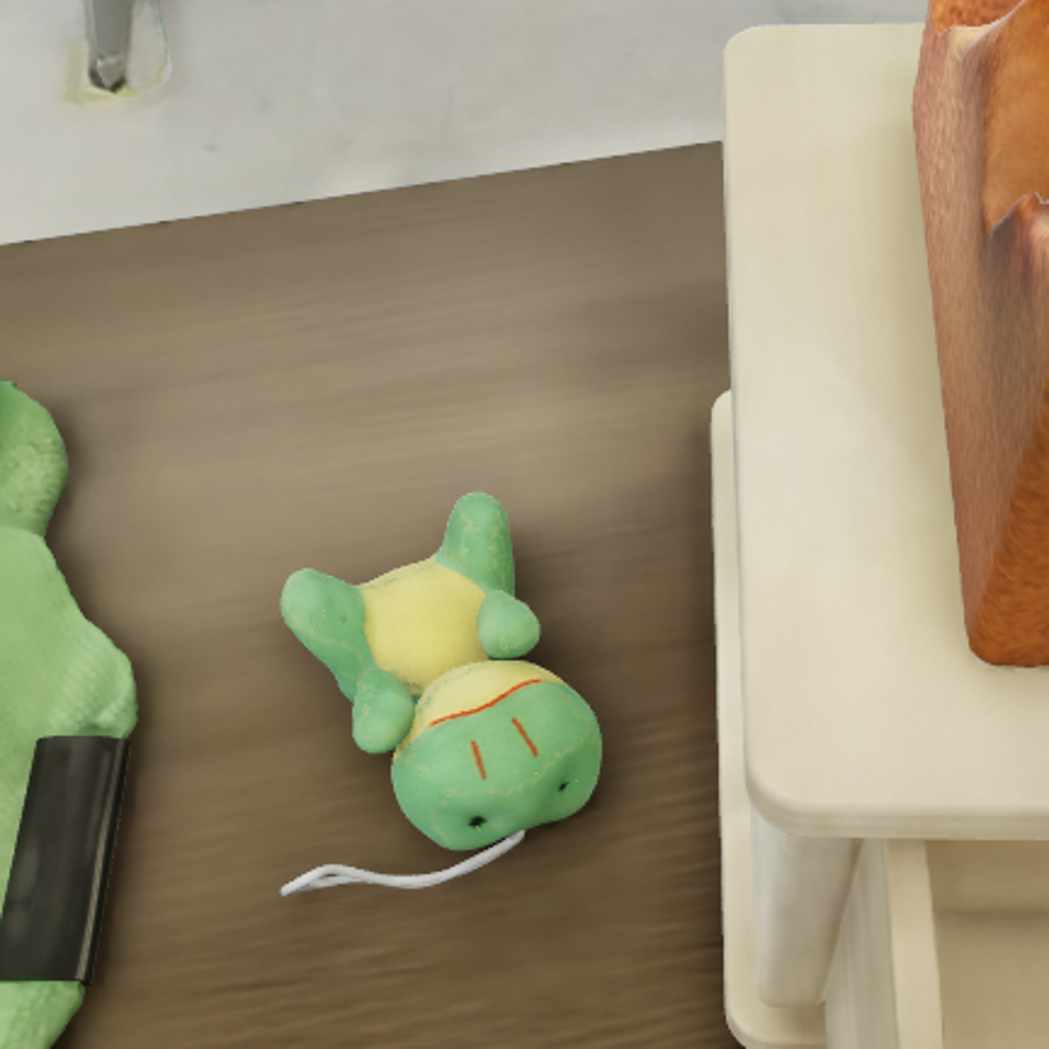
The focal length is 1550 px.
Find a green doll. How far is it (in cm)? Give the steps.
Pixel: (501, 729)
Opposite edges: (339, 580), (467, 871)
Span in pixels = sqrt((467 - 339)**2 + (871 - 580)**2) = 318 px
Physical span ~ 6.2 cm
Distance from the camera = focal length * physical span / span in pixels = 1550 * 6.2 / 318 = 30.2 cm
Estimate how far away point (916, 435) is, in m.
0.220
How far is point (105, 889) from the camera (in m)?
0.299
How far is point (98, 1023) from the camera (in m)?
0.288
